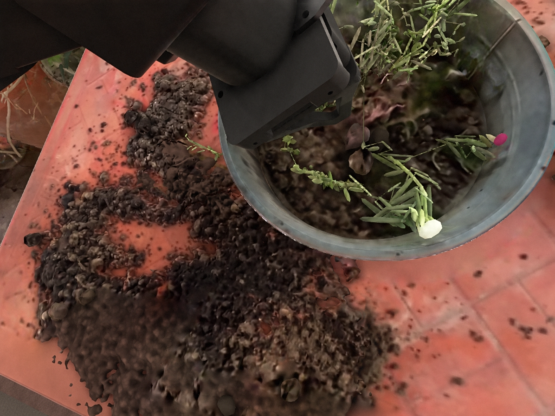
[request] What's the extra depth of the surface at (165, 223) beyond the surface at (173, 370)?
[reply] approx. 1.9 inches
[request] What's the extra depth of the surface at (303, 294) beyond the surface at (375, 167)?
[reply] approx. 1.8 inches
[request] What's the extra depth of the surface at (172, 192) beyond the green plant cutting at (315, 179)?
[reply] approx. 5.6 inches
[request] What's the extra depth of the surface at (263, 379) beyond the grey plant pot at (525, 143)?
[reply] approx. 3.6 inches
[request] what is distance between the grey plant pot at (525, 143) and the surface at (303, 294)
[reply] approx. 8.3 inches
